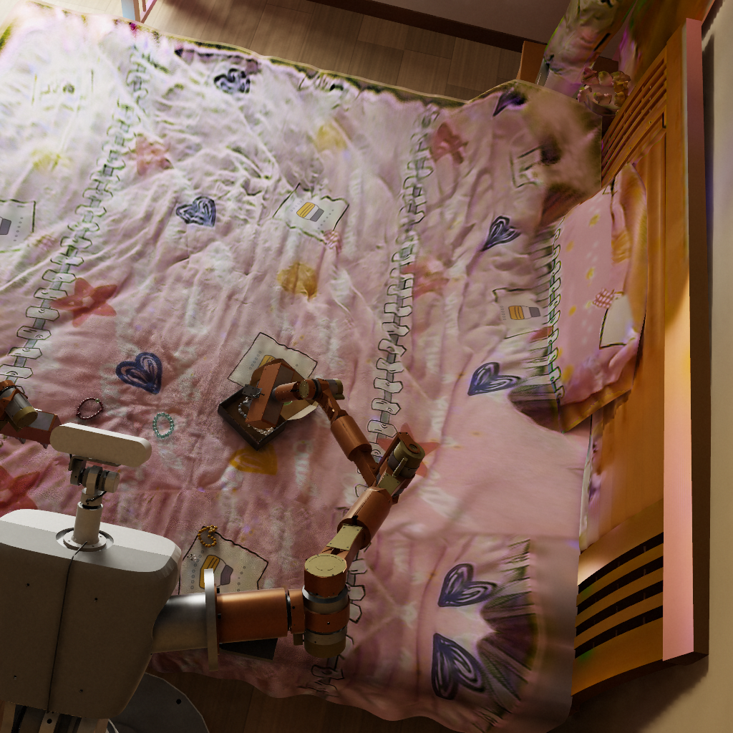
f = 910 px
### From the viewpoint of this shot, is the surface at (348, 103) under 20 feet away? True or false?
True.

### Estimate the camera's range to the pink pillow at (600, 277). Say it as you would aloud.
Eight feet.

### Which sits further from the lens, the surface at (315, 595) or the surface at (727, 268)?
The surface at (727, 268).

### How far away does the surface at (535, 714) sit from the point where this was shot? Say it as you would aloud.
Seven feet.

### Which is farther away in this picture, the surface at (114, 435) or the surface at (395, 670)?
The surface at (395, 670).

